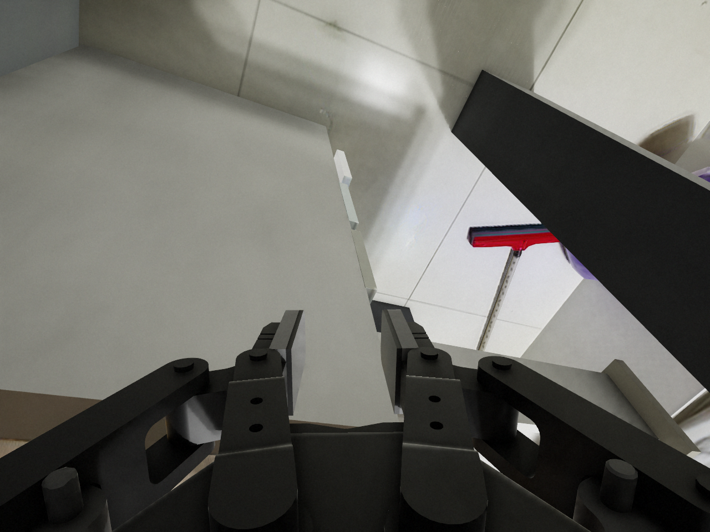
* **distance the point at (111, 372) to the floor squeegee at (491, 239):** 100.9cm
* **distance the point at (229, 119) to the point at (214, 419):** 70.4cm
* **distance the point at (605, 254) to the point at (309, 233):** 36.1cm
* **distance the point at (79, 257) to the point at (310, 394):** 21.8cm
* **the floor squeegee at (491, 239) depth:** 111.6cm
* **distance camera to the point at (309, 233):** 50.4cm
